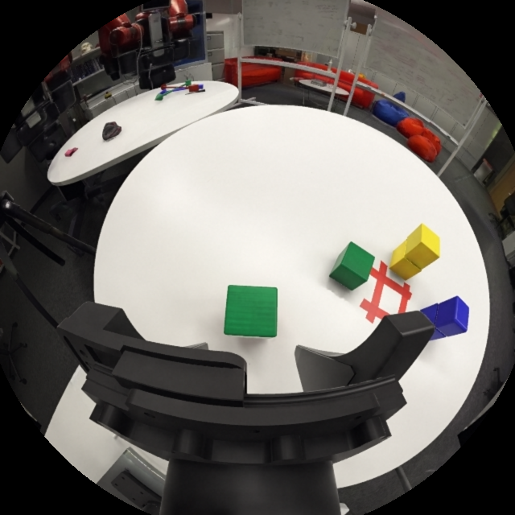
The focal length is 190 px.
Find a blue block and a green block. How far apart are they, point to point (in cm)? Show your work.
Blue block: pixel (458, 318), depth ≈ 16.7 cm
Green block: pixel (241, 321), depth ≈ 17.1 cm
Offset across the image ≈ 32.5 cm
Depth offset = 17.1 - 16.7 = 0.4 cm
Distance = √(offset across the image² + depth offset²) = √(32.5² + 0.4²) = 32.5 cm
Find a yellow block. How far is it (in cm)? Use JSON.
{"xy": [420, 242], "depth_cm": 22.6}
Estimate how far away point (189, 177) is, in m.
0.399
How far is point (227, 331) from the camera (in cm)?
16.6
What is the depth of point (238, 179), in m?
0.397
